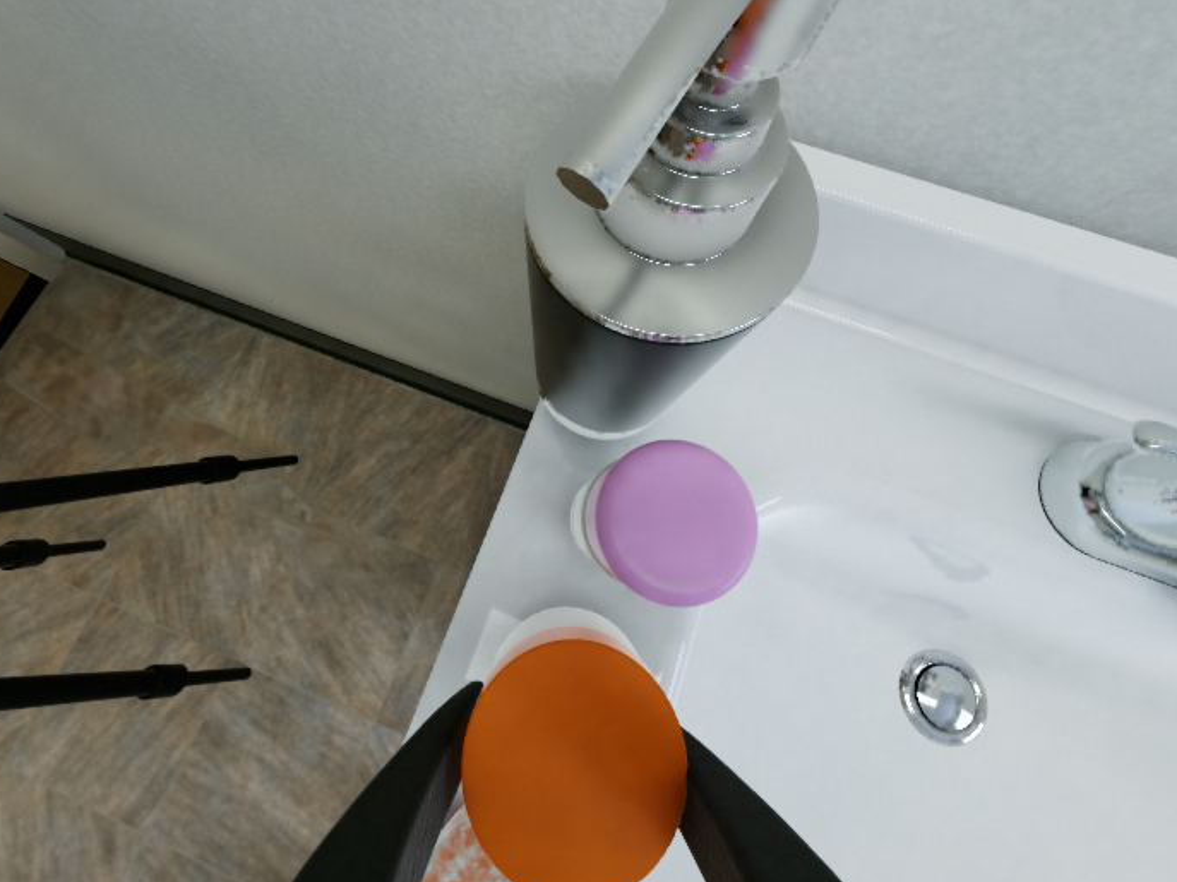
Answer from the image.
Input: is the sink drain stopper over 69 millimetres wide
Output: No
